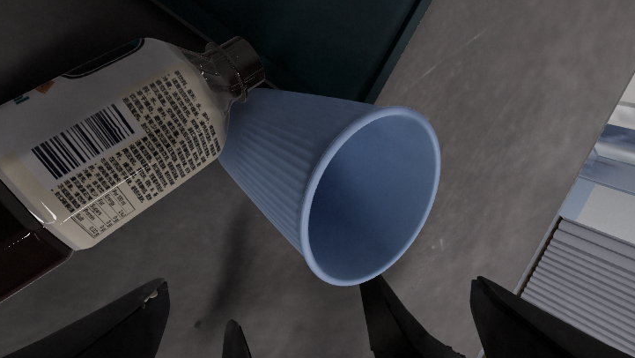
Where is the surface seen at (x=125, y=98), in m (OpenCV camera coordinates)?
(-0.070, -0.029, 0.157)

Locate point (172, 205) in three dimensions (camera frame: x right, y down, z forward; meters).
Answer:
(-0.083, 0.015, 0.246)

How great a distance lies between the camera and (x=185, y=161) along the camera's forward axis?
0.179m

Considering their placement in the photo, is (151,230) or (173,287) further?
(173,287)

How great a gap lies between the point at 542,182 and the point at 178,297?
49.4 cm

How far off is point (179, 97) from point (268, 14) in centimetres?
9.4

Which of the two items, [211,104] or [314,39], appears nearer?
[211,104]

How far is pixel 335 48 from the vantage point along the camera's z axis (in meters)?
0.272

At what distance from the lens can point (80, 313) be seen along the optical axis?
0.235 m

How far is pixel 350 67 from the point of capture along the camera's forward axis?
0.285 meters

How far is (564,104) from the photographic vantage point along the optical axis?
0.522 metres

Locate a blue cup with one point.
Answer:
(299,153)

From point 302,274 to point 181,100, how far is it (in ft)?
0.666

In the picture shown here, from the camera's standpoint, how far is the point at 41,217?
14.9 centimetres

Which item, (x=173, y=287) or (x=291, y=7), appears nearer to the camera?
(x=291, y=7)

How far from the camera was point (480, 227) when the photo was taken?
50.0 cm

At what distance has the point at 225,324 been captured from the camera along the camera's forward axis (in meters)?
0.303

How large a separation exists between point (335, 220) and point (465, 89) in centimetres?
22.0
